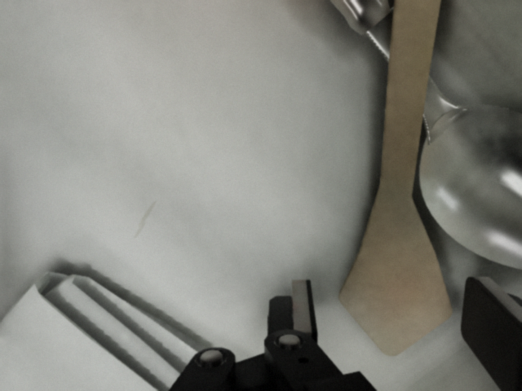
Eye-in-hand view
Q1. I need the offset from my fingertips to the spot at pixel (420,362) along my own left/right, up/down and forward/back axes.
A1. 1.6 centimeters right, 2.6 centimeters down, 0.6 centimeters forward

Q2. I need the offset from my fingertips to the spot at pixel (241,337) along my own left/right, up/down and forward/back axes.
A2. 4.7 centimeters left, 1.7 centimeters down, 0.6 centimeters forward

Q3. I need the offset from my fingertips to the spot at pixel (357,327) along my own left/right, up/down and forward/back axes.
A3. 0.7 centimeters left, 1.2 centimeters down, 0.5 centimeters forward

